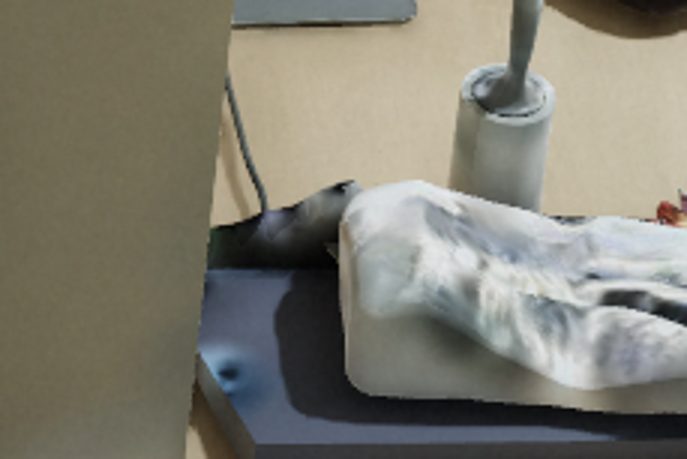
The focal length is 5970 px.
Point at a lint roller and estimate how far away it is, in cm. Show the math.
Location: (499, 103)
Edge pixels: (468, 72), (548, 82)
Span in pixels = √((548 − 468)² + (82 − 72)²) = 81 px
Physical span ≈ 5.4 cm
Distance = focal length × physical span / span in pixels = 5970 × 5.4 / 81 = 398.0 cm
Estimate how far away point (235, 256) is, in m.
3.95
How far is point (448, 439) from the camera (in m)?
3.83
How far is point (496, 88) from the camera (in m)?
3.98
